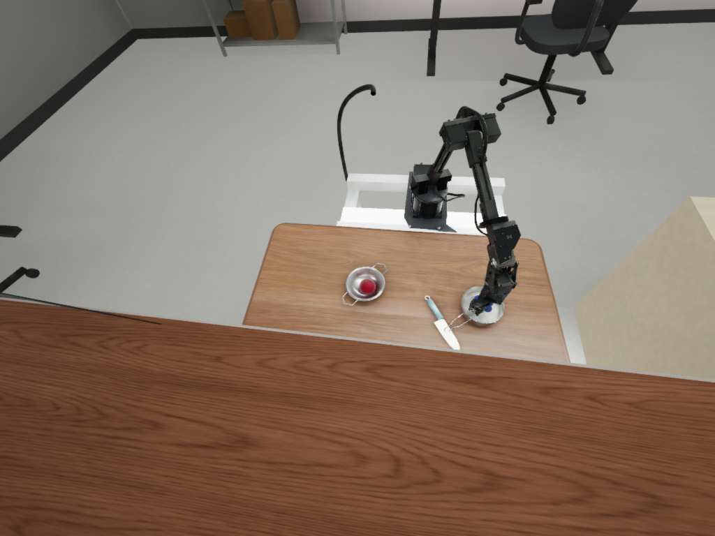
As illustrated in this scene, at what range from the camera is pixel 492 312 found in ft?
2.51

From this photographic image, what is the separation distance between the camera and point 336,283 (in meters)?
0.85

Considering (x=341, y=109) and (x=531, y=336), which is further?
(x=341, y=109)

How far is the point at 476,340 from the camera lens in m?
0.73

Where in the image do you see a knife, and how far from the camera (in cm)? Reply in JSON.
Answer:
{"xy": [453, 344], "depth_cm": 72.9}

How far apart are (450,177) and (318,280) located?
1.478 feet

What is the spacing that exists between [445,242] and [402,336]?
30.2cm

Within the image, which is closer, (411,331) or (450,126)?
(450,126)

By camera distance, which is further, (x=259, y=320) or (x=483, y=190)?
(x=259, y=320)

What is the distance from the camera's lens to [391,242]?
0.91m

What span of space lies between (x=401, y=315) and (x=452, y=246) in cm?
25.5

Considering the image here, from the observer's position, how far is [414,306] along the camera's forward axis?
2.598 ft

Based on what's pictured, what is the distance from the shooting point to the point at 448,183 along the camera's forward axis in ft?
3.43

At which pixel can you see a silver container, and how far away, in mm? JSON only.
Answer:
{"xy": [371, 271], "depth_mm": 832}

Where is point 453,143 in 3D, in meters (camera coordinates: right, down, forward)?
(0.181, -0.235, 0.608)

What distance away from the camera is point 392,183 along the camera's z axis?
1.07 metres

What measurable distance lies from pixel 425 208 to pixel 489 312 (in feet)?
1.10

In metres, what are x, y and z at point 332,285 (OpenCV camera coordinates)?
(-0.067, 0.045, 0.843)

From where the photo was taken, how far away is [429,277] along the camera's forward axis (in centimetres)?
83.3
